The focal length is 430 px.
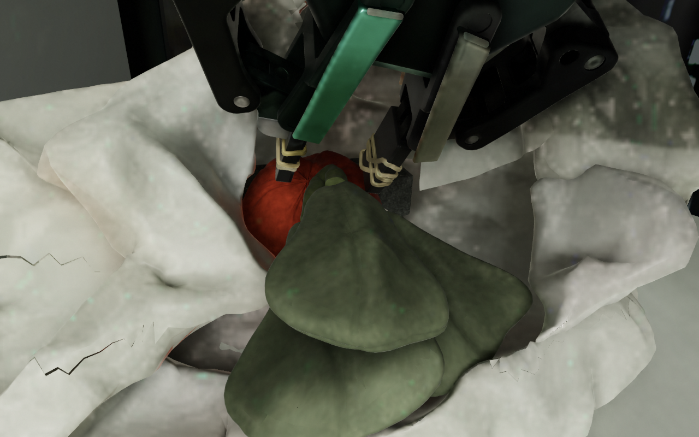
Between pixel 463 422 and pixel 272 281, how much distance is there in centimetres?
7.2

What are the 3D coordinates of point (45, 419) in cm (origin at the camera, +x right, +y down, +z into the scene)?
(-9.0, 6.0, 12.7)

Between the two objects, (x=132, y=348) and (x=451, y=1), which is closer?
(x=451, y=1)

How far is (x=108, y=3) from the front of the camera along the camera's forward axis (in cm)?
125.0

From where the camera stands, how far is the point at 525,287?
15.9cm

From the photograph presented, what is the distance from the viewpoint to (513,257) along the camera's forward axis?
27.8 centimetres

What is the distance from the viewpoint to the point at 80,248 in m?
0.176

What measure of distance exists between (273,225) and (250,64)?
0.093m

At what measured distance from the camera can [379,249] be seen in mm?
138

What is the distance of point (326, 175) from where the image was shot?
0.628 ft

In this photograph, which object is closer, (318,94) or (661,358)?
(318,94)

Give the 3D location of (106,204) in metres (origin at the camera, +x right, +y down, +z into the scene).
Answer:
(-0.081, -0.005, 0.143)

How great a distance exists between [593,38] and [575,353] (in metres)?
0.102

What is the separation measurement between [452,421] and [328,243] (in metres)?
0.066

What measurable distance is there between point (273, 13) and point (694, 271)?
11.76 inches

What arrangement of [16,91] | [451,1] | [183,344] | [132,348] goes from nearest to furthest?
1. [451,1]
2. [132,348]
3. [183,344]
4. [16,91]

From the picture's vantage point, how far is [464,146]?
0.554ft

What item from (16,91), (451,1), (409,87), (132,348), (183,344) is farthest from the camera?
(16,91)

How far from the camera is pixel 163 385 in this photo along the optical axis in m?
0.164

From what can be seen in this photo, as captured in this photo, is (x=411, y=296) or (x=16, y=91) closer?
(x=411, y=296)

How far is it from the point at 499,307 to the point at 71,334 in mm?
141

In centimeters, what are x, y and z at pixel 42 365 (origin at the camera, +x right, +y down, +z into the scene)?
(-9.0, 4.3, 12.5)

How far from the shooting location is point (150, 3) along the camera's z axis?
1.545 m
